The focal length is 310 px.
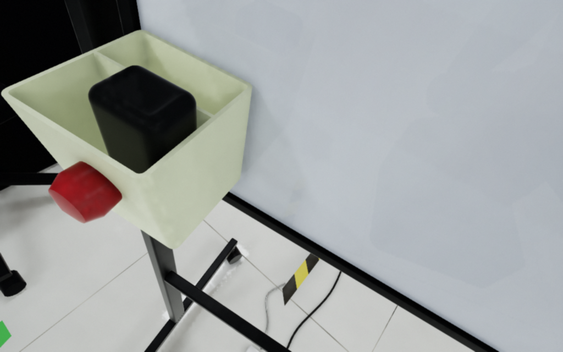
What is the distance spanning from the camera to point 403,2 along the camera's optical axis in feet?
0.47

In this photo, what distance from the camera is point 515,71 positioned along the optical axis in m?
0.14

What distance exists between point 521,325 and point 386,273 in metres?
0.10

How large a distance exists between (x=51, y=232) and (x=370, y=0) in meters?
1.31

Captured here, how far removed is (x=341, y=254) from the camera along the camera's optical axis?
0.29 m

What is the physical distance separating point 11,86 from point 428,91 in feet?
0.74

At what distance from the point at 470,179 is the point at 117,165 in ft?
0.63

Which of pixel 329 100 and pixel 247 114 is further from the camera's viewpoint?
pixel 247 114

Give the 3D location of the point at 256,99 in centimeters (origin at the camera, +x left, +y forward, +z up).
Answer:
(1.8, 22.3, 5.4)

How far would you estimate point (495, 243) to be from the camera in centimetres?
20.1

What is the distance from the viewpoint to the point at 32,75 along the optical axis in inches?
39.66

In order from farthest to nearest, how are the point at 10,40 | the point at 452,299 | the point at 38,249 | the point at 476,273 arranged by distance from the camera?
the point at 38,249
the point at 10,40
the point at 452,299
the point at 476,273

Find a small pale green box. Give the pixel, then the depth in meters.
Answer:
[221, 118], 0.193 meters

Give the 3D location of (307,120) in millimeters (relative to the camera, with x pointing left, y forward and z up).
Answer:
(-18, 212, 38)

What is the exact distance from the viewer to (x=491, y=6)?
0.419 ft

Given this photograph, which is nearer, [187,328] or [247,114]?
[247,114]

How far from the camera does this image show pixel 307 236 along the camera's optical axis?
30.3 cm

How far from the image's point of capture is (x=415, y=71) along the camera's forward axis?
0.518ft
